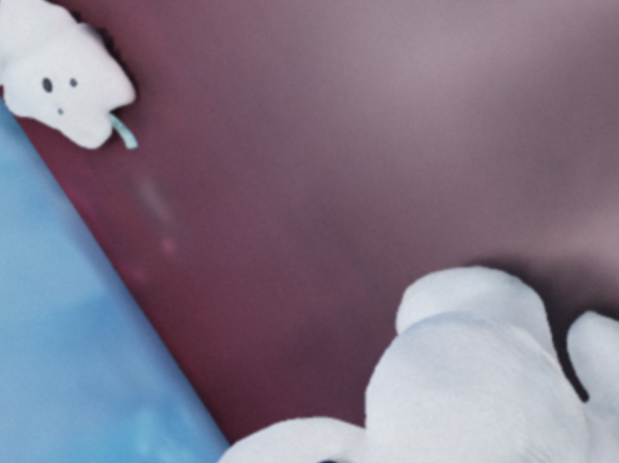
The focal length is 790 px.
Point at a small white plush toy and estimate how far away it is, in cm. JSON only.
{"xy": [67, 62], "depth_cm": 35.4}
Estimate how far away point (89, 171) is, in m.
0.40
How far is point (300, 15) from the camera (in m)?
0.35
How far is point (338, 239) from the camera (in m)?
0.38
